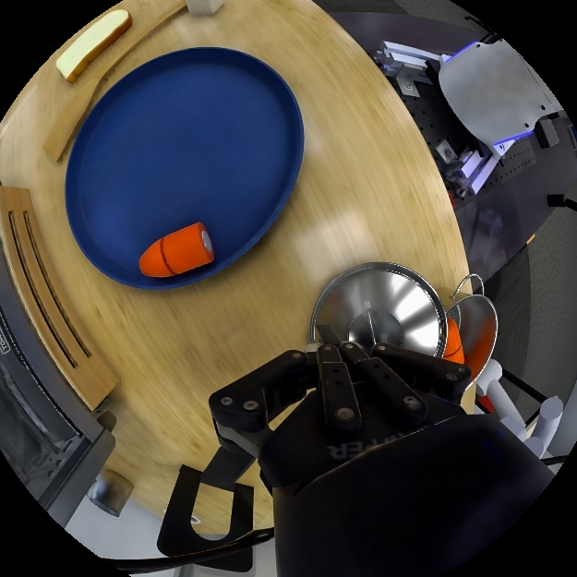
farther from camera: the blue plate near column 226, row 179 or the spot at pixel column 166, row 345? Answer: The spot at pixel column 166, row 345
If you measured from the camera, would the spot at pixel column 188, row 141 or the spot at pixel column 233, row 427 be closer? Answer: The spot at pixel column 233, row 427
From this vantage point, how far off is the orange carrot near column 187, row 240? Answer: 148 millimeters
